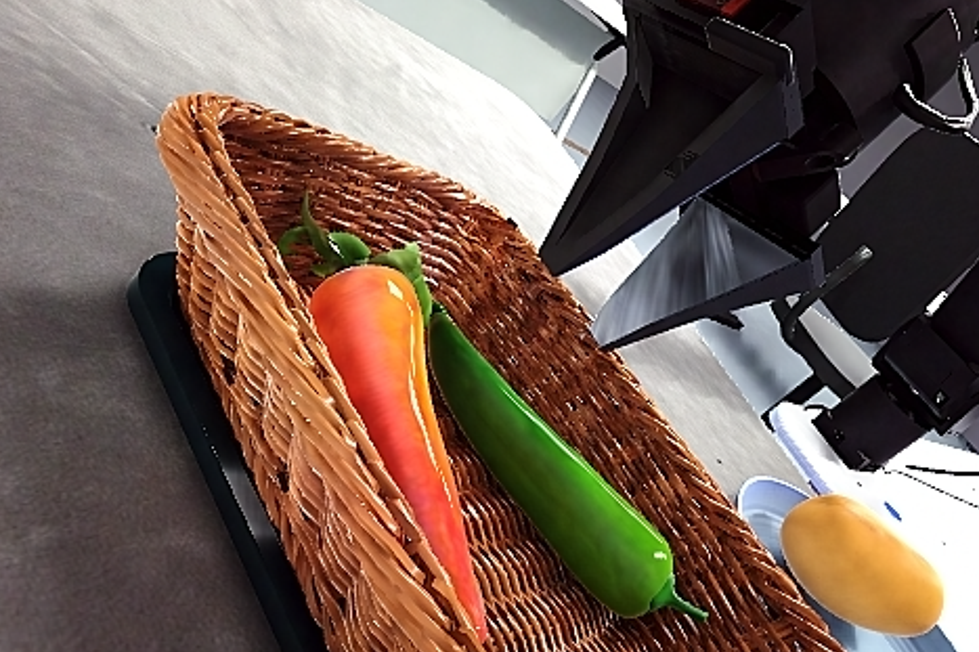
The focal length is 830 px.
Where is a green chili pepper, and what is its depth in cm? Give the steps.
Location: (581, 527)
Edges: (427, 356), (665, 605)
Size in pixels = √((665 - 427)² + (605 - 356)²) = 344 px
Physical size ≈ 12.8 cm
Depth = focal length × physical size / size in pixels = 830 × 12.8 / 344 = 30.9 cm
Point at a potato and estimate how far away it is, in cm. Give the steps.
Location: (843, 567)
Edges: (826, 607), (894, 532)
Size in pixels = √((894 - 826)² + (607 - 532)²) = 101 px
Physical size ≈ 5.4 cm
Depth = focal length × physical size / size in pixels = 830 × 5.4 / 101 = 44.4 cm
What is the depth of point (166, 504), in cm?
24.2
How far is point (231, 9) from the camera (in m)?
0.548
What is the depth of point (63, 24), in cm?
39.8
